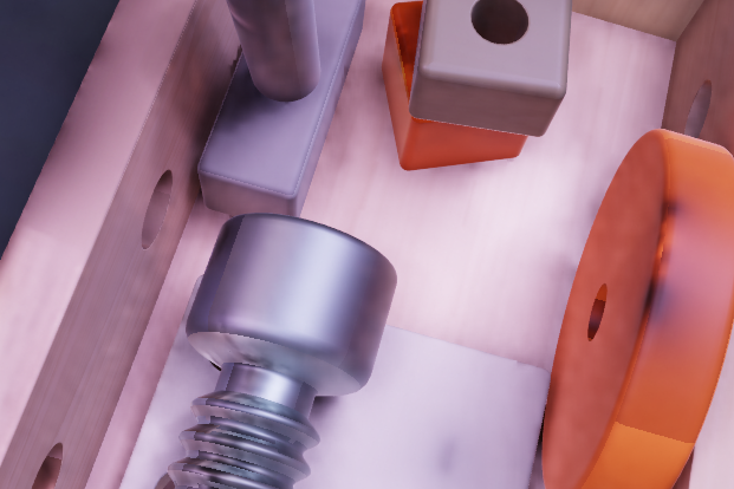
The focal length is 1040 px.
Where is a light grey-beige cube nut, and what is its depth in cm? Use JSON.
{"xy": [515, 43], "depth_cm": 20.0}
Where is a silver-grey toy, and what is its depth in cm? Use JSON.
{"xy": [264, 273], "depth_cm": 17.9}
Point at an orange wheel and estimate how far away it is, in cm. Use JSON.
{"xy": [597, 430], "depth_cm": 16.7}
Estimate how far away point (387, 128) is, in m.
0.243
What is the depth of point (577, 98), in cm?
25.3
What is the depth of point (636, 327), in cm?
16.1
